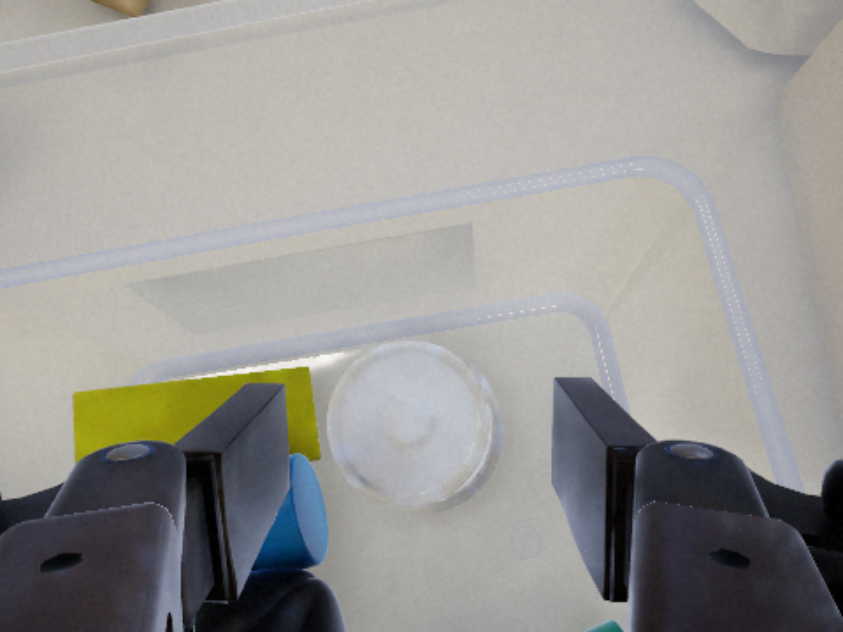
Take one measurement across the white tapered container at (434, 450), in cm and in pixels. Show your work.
True size: about 3.7 cm
Edge pixels: (378, 501), (453, 352)
Apparent size = sqrt((453 - 378)^2 + (501 - 352)^2) = 167 px
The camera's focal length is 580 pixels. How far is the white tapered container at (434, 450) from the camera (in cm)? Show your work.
Depth = focal length * true size / apparent size = 580 * 3.7 / 167 = 12.9 cm
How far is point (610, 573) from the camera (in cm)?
7.8
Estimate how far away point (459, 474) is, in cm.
12.7
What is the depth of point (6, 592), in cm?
3.5
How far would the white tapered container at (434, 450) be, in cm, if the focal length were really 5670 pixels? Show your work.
Depth = focal length * true size / apparent size = 5670 * 3.7 / 167 = 125.6 cm
